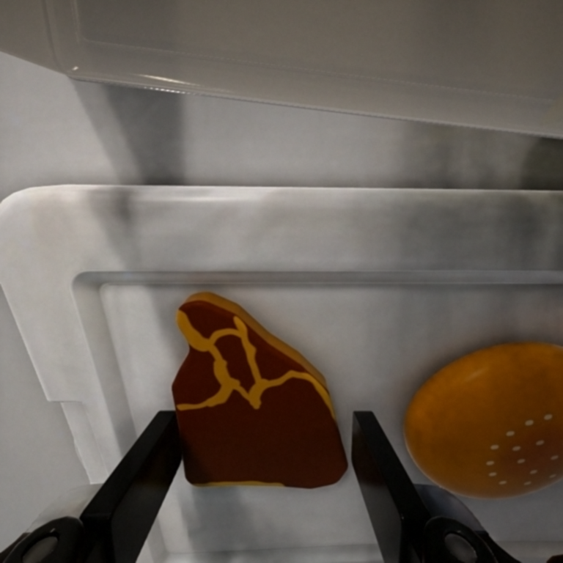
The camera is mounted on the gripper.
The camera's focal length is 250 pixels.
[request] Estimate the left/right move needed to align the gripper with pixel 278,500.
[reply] Maybe 0.005 m to the right.
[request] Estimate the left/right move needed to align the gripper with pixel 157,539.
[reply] Maybe 0.053 m to the left.
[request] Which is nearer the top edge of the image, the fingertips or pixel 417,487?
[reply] The fingertips are nearer the top of the image than pixel 417,487.
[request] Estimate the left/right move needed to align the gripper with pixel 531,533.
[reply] Maybe 0.136 m to the right.
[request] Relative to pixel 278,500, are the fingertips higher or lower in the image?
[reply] In the image, the fingertips appear higher than pixel 278,500.
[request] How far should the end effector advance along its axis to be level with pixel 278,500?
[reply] Approx. 0.010 m.
